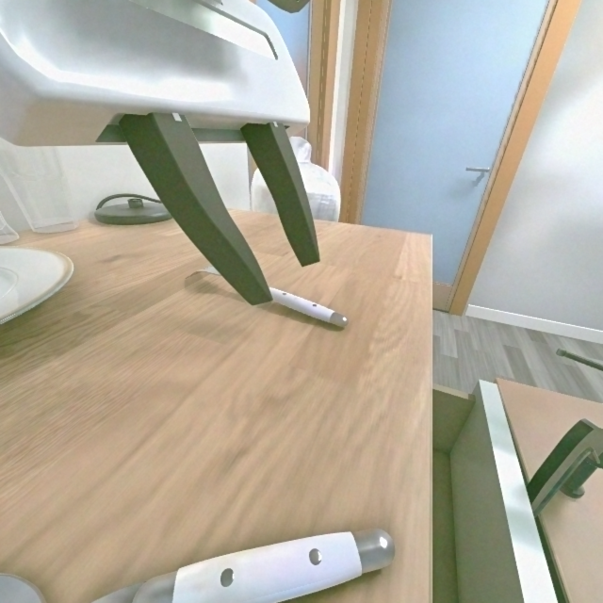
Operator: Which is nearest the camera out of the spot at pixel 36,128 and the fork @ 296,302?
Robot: spot at pixel 36,128
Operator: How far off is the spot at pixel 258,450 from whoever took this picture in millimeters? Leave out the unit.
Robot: 141
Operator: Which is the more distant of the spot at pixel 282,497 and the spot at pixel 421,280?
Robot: spot at pixel 421,280
